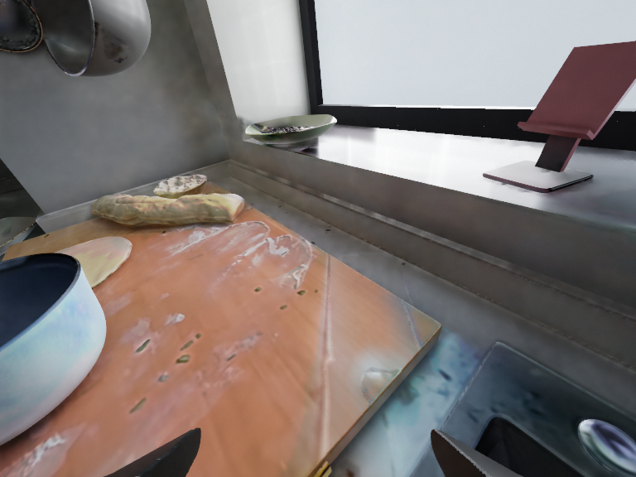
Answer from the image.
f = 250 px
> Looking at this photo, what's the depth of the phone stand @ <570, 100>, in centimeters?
25.3 cm.
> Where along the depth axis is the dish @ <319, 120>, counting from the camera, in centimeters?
63.1 cm.
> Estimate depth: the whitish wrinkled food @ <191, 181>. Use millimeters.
568 mm.
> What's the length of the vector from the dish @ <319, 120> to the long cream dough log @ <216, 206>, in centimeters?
35.0 cm.
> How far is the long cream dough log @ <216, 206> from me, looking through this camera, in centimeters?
45.6 cm.
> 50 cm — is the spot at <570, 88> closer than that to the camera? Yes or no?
Yes.
